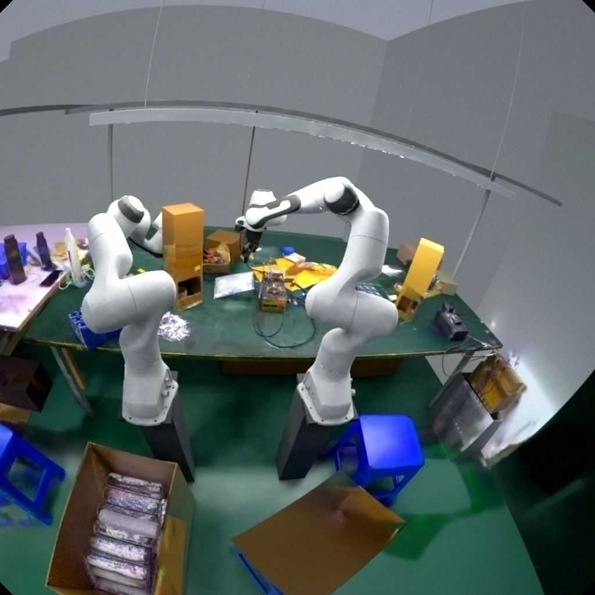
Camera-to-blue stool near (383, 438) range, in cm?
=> Looks like 111.6 cm.
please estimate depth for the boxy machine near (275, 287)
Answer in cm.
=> Roughly 127.9 cm.
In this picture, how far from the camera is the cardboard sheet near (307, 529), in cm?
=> Somewhere near 74.0 cm.
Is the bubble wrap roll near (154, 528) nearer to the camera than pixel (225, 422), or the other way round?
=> The bubble wrap roll near (154, 528) is closer to the camera.
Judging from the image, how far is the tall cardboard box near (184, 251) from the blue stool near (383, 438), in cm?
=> It's about 115.4 cm.
